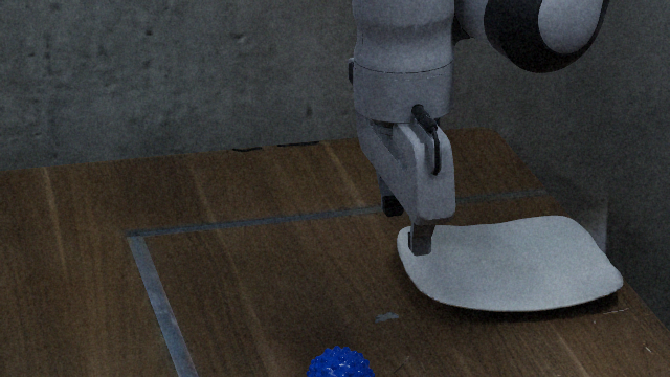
How far does point (504, 50) lie from the point of view of this shot, in m?
1.64 meters
How far does point (668, 263) lie from the point of view of this shot, in m?
2.59 meters
How far does the white plate @ (471, 269) lie from the point of view of this shot, in m?
2.05 meters
How far does point (271, 5) lie from the point of view of this shot, in m?
2.34 meters
How far does point (98, 228) lie from the point of view of this shot, in m?
2.17 meters
How far does point (598, 256) lie from the point of view of this shot, in m?
2.05 meters
